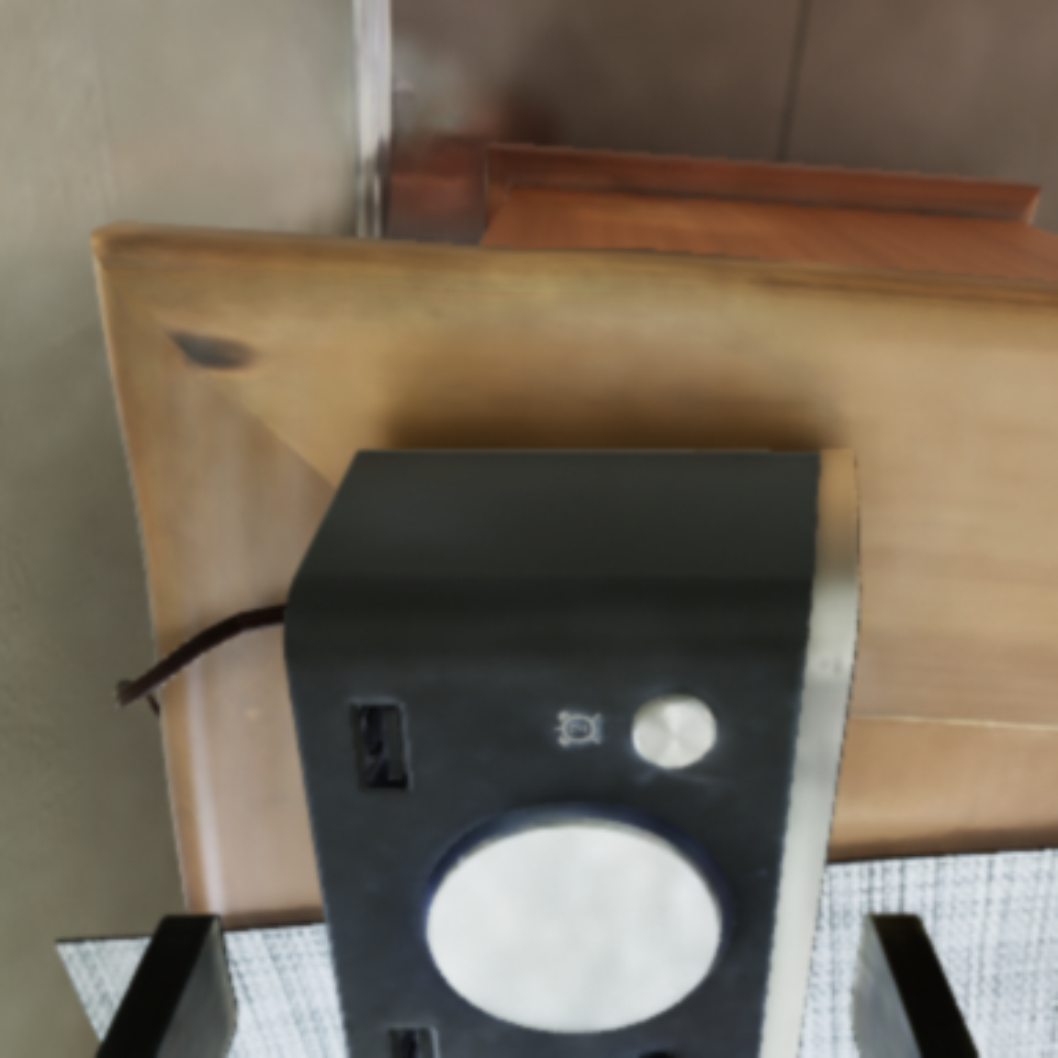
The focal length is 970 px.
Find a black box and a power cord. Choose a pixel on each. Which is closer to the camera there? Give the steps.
Black box: pixel (513, 805), depth ≈ 12.5 cm
Power cord: pixel (133, 690), depth ≈ 19.1 cm
Comparison: 12.5 < 19.1
Answer: black box
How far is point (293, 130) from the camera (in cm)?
52.4
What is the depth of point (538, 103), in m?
0.73
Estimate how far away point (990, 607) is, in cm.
18.5
